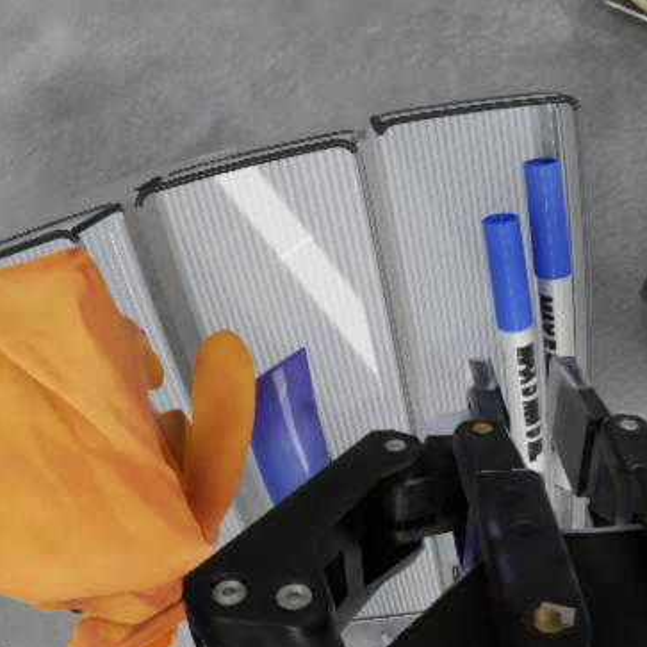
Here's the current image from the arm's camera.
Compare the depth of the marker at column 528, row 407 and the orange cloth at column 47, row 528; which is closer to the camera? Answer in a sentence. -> The orange cloth sits closer.
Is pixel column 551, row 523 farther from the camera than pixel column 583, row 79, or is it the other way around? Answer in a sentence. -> It would be pixel column 583, row 79.
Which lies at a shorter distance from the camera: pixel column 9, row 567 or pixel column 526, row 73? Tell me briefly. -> Going with pixel column 9, row 567.
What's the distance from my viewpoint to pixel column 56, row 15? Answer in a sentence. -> It's 22.4cm away.
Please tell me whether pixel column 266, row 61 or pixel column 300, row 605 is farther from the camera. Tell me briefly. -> Pixel column 266, row 61, I'd say.
